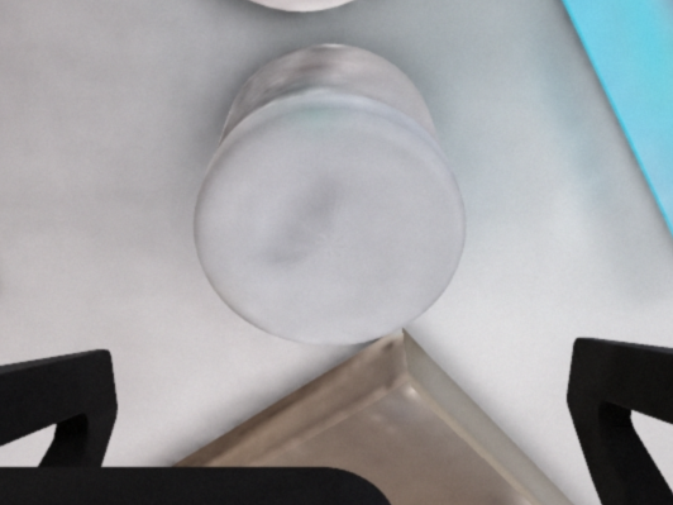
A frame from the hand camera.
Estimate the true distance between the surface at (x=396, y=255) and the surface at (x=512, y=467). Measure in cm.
around 13.0 centimeters
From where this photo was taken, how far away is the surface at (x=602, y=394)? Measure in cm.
around 11.1 centimeters
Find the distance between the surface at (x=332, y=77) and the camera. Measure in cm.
around 14.9 centimeters
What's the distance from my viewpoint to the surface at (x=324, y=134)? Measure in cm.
around 13.2 centimeters
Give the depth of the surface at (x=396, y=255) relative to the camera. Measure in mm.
around 147 millimeters
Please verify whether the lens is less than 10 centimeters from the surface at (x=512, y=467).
nope
